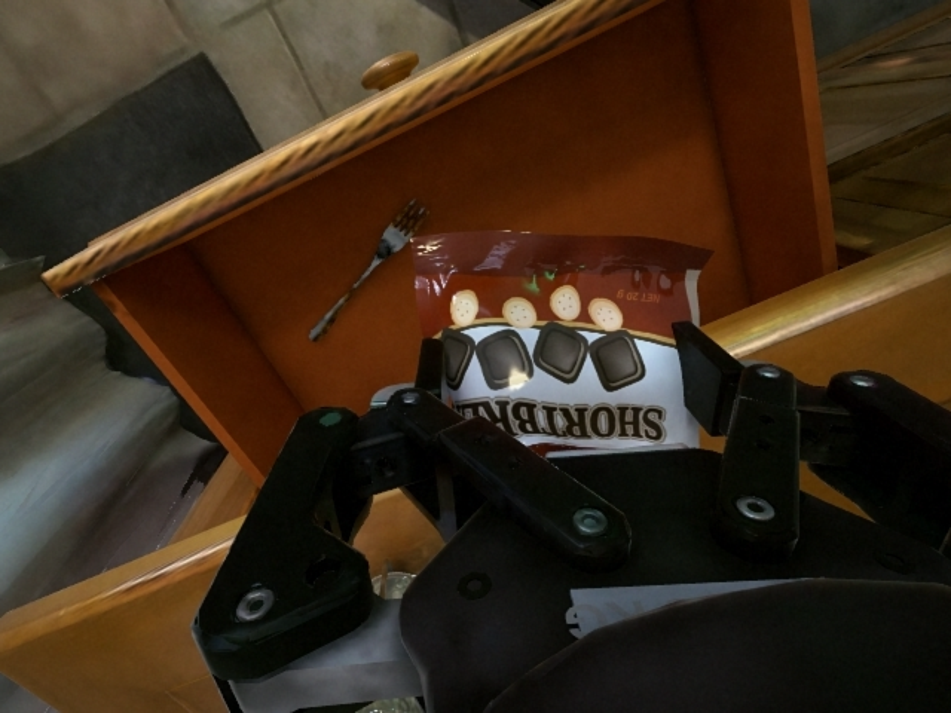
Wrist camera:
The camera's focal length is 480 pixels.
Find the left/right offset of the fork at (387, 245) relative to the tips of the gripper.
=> Left by 9.9 centimeters.
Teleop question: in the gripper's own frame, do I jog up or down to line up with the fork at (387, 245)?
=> Down.
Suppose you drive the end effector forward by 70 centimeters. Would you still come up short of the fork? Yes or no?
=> No.
